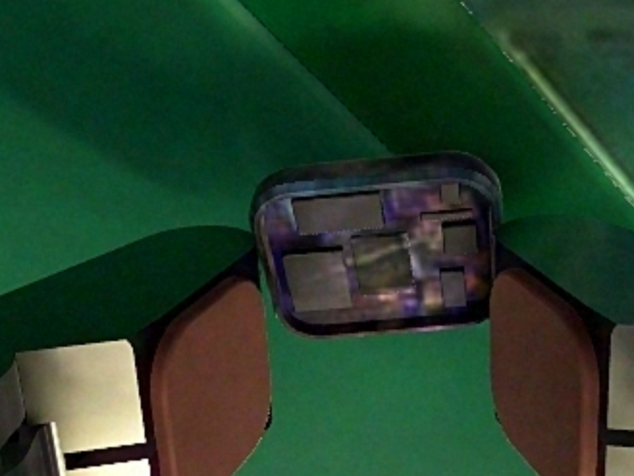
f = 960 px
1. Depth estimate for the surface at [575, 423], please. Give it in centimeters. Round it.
13 centimeters.
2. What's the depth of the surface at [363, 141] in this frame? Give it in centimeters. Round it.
Close to 19 centimeters.
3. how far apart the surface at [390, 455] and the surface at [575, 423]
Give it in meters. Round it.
Roughly 0.14 meters.
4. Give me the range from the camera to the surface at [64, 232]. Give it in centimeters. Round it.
Maybe 21 centimeters.
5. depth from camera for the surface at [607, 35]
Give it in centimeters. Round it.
Somewhere near 17 centimeters.
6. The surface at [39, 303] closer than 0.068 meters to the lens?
Nope.
